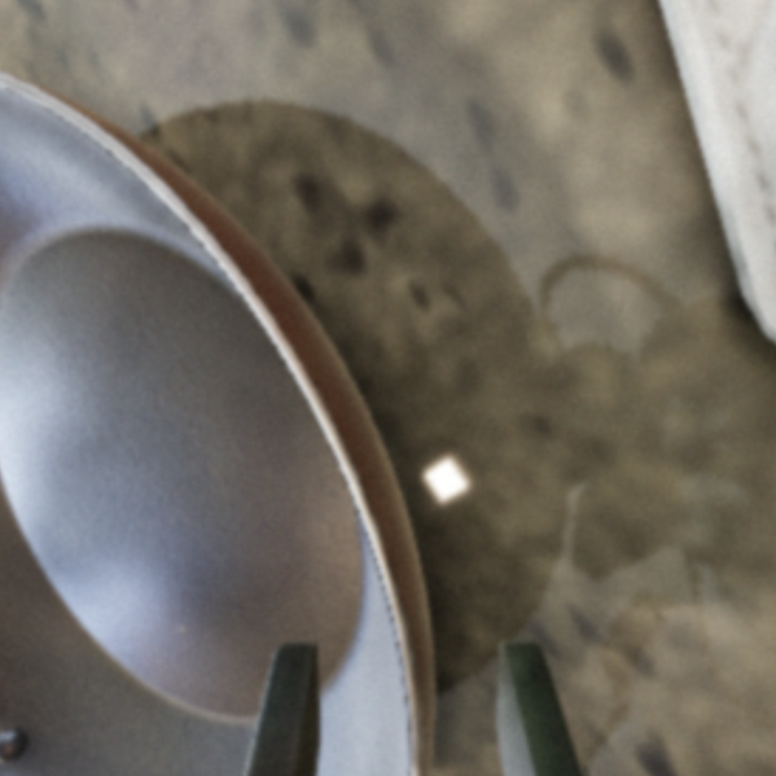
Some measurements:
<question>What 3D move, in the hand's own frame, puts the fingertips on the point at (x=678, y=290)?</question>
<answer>Right by 0.042 meters, then up by 0.063 meters, then forward by 0.016 meters.</answer>
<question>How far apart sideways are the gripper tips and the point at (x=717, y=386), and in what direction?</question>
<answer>Right by 0.049 meters.</answer>
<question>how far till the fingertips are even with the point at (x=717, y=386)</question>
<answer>0.012 meters.</answer>
